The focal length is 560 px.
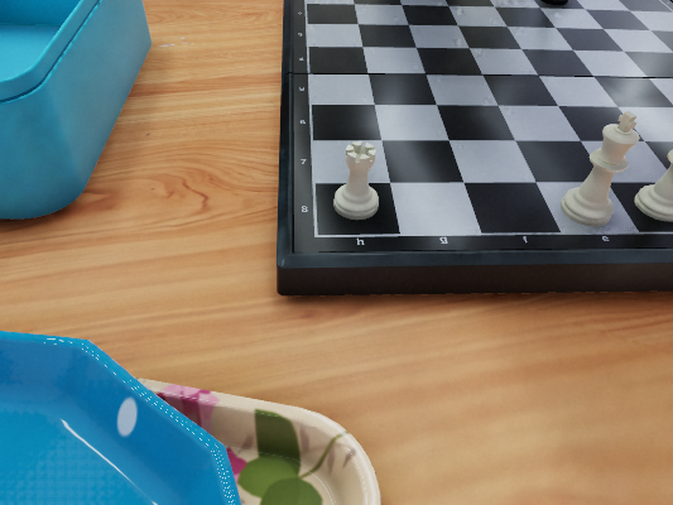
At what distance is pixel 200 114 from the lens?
30.1cm

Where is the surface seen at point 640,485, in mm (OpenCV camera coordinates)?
(91, 70, 169)

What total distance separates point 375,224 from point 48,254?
0.131m

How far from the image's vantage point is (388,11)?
36.5 cm

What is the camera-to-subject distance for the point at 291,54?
316 millimetres

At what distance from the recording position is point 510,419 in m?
0.182

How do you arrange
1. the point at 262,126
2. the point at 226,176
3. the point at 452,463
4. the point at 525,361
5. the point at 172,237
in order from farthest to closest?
the point at 262,126
the point at 226,176
the point at 172,237
the point at 525,361
the point at 452,463

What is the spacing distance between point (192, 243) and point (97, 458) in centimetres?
10.2

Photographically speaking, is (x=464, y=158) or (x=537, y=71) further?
(x=537, y=71)

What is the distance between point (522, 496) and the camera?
6.47 inches

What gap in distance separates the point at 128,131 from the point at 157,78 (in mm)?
55

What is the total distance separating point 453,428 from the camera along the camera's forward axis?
0.586 feet

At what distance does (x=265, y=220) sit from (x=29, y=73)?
4.09 inches

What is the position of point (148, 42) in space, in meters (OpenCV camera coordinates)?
(-0.116, -0.129, 0.344)

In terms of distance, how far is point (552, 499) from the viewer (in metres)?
0.164

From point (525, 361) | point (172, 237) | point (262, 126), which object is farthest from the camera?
point (262, 126)

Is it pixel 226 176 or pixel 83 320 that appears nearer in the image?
pixel 83 320

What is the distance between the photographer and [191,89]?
0.319 metres

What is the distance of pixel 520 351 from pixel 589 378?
0.078ft

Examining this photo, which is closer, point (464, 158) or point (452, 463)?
point (452, 463)

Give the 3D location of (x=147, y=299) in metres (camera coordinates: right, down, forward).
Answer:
(-0.071, 0.018, 0.209)

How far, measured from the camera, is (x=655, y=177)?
0.814 feet

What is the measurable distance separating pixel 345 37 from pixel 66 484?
27.9cm
